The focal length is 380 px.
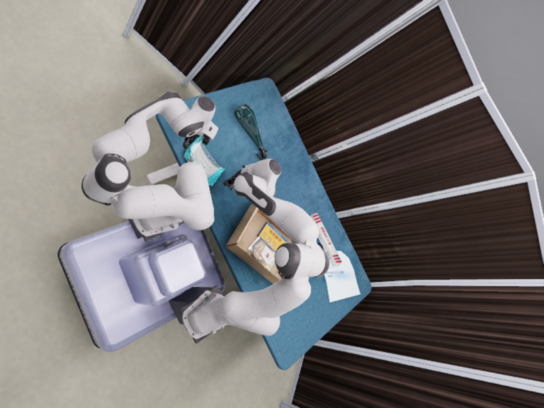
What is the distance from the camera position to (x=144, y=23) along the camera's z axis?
7.686ft

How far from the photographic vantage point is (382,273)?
230.9 cm

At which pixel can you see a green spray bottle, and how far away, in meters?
[246, 117], 1.912 meters

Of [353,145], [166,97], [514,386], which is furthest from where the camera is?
[353,145]

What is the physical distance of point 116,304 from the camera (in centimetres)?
183.6

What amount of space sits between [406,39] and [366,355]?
1.761 meters

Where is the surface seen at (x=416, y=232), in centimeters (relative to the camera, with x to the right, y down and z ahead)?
(81.3, 16.1, 210.9)

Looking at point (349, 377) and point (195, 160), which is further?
point (349, 377)

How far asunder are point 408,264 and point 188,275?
125.2 cm

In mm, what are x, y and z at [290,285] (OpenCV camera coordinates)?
(63, 276, 1268)

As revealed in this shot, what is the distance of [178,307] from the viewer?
1.896m

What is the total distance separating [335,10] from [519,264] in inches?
55.61

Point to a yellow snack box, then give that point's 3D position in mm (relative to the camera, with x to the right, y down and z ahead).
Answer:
[269,233], at (-13, 152, 1945)

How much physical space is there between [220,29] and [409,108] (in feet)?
3.697

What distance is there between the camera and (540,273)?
63.43 inches

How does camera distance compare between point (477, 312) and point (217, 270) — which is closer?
point (477, 312)

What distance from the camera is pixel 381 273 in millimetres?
2313

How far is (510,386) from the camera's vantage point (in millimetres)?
1615

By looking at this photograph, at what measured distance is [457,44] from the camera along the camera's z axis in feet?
4.884
